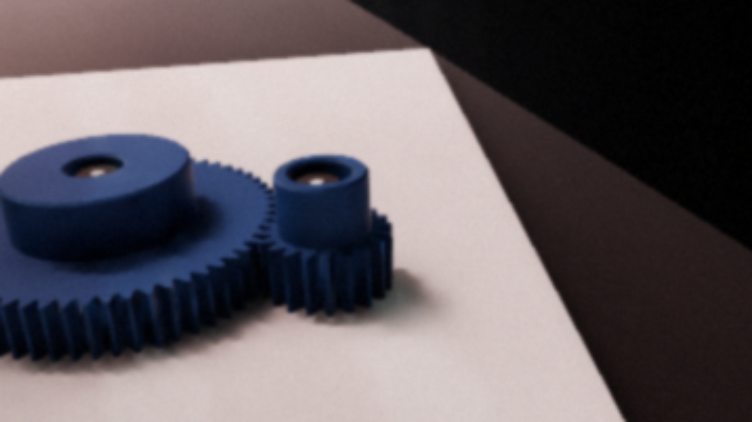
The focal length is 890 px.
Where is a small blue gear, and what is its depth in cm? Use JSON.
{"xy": [347, 246], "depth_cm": 14.2}
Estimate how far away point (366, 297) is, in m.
0.144
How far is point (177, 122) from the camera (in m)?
0.237
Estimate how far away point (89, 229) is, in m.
0.142
